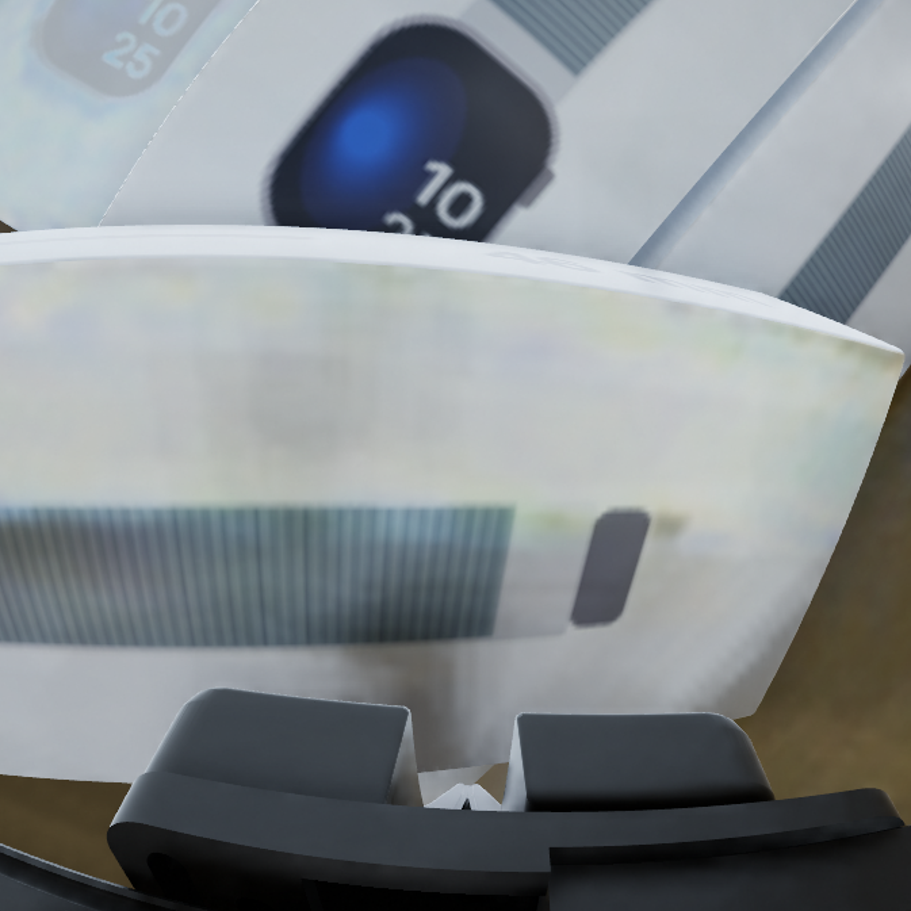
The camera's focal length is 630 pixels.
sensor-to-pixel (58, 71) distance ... 3.3 inches
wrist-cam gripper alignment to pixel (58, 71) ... left by 3.2 inches; up by 6.9 inches
